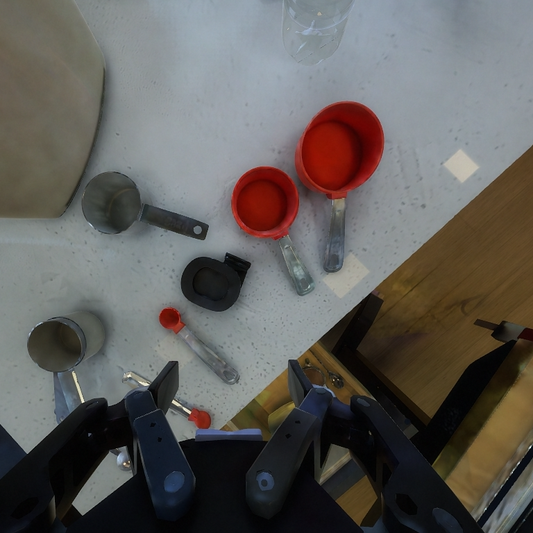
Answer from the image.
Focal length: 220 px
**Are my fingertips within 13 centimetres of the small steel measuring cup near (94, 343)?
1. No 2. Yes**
1

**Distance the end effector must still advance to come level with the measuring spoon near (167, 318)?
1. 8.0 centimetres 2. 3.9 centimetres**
1

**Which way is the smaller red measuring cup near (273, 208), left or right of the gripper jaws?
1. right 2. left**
1

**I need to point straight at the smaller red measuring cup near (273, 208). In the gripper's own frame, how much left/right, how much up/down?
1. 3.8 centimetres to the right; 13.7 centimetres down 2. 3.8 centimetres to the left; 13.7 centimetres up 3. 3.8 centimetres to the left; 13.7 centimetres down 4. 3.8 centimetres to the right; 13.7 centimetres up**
4

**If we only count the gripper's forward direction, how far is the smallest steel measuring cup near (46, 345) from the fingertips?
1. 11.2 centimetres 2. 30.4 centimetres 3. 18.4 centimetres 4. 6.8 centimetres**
4

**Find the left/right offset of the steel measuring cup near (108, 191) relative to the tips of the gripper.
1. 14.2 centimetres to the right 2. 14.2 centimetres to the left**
2

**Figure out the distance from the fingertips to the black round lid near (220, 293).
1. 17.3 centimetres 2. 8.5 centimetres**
2

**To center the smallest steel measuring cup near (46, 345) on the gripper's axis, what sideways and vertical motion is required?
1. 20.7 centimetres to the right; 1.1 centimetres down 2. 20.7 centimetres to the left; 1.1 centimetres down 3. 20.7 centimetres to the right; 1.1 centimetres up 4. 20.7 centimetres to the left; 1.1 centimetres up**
2

